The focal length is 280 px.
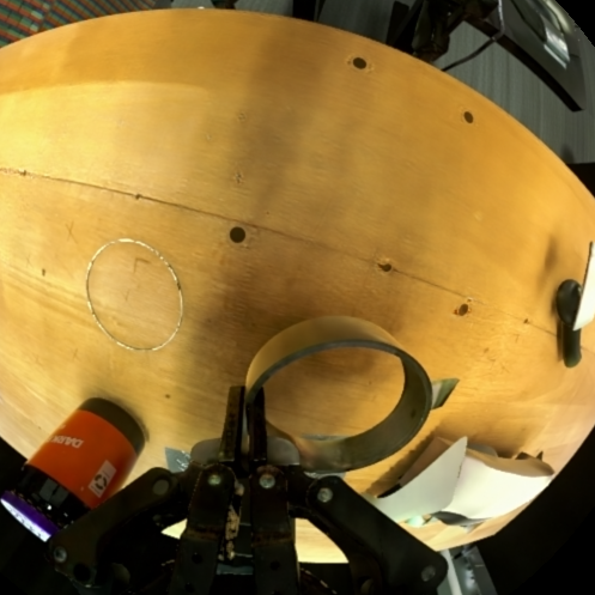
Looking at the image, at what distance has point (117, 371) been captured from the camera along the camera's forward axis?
0.584 feet

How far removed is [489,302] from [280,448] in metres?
0.174

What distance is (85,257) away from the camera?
150 mm

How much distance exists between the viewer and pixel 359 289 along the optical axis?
163 mm

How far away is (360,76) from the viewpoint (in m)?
0.124

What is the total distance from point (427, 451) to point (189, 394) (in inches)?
8.05

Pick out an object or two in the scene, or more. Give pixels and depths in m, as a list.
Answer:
- tape roll [405, 412]: 0.125 m
- dark jar [98, 456]: 0.135 m

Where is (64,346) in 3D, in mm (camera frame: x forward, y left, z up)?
(172, 196, -47)

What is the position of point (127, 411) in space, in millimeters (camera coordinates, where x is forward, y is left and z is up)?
(191, 142, -102)

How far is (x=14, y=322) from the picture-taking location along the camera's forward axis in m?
0.164

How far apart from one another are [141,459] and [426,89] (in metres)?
0.387

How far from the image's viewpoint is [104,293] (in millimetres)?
159

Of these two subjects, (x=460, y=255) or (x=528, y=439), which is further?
(x=528, y=439)

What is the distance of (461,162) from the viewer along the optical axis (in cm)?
14.1

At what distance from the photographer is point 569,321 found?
15.6cm

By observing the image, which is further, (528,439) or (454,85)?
(528,439)

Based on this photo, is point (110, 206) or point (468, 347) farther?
point (468, 347)

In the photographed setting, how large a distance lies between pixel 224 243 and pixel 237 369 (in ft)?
0.274
